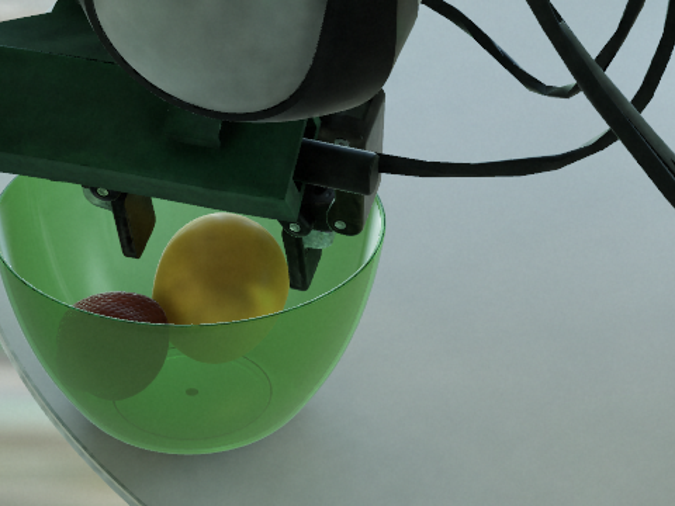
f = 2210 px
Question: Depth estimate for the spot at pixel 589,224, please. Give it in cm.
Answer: 102.0

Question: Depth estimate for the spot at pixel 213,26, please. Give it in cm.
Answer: 56.4

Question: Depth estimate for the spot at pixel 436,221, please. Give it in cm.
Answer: 101.9

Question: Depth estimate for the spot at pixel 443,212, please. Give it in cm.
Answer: 102.6

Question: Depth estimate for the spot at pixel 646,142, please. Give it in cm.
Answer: 54.3

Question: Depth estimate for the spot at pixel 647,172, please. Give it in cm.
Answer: 54.2

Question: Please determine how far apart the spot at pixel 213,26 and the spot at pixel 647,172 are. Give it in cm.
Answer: 11.6

